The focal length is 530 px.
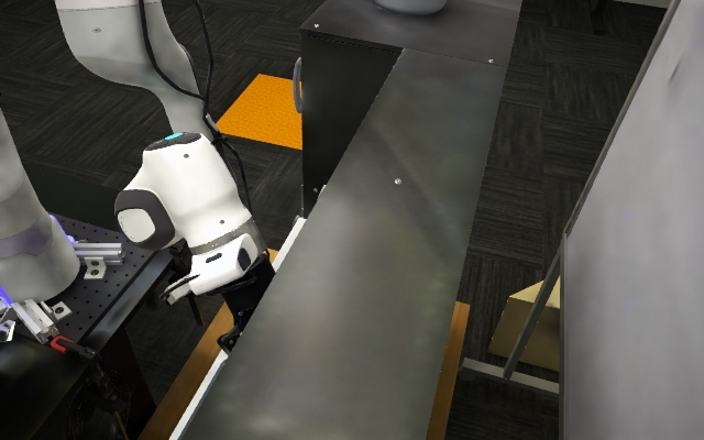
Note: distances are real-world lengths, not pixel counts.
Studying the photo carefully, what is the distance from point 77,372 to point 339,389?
26.68 inches

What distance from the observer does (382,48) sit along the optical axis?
2.379ft

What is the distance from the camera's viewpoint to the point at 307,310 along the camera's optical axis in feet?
1.27

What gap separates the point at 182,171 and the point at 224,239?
95mm

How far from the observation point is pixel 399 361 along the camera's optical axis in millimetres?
360

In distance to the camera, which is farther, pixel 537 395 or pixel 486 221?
pixel 486 221

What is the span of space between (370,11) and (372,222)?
46.4 cm

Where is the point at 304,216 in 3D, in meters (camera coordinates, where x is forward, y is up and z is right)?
(0.993, 0.007, -0.090)

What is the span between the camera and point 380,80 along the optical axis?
0.76 metres

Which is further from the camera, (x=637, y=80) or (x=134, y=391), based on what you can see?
(x=134, y=391)

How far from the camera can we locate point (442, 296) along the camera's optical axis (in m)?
0.40

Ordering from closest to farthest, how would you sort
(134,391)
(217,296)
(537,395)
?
(134,391)
(537,395)
(217,296)

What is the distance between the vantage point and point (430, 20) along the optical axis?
2.582 feet

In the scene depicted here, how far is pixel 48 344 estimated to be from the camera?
0.87m

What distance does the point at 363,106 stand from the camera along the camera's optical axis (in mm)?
798

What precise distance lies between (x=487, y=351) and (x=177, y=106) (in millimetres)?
1353

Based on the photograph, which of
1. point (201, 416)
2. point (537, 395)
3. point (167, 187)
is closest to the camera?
point (201, 416)

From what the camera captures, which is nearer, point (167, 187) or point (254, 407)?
point (254, 407)

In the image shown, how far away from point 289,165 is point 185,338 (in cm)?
97.0

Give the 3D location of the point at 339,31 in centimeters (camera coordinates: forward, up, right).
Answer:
(74.1, 26.4, -1.8)

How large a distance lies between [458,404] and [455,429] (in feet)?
0.27

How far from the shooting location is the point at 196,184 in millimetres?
623

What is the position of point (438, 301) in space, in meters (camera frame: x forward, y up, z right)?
(0.400, -0.062, 0.065)
